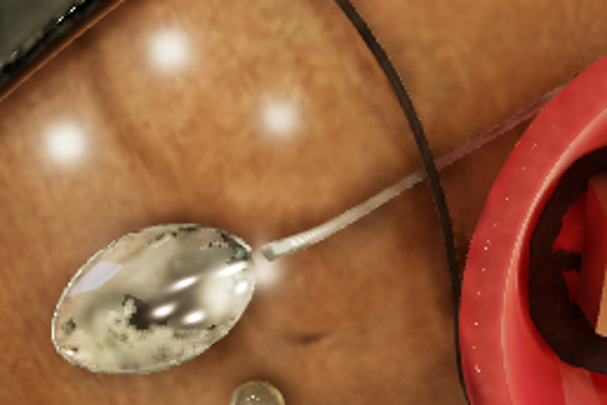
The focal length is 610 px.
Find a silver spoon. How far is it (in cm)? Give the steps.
Location: (165, 279)
Opposite edges: (56, 347), (249, 251)
Size in pixels = √((249 − 56)² + (347 − 251)²) = 216 px
True size ≈ 6.8 cm
Distance = focal length × true size ÷ size in pixels = 610 × 6.8 ÷ 216 = 19.2 cm
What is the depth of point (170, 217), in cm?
19.2
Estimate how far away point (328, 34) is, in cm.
18.3
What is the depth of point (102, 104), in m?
0.187
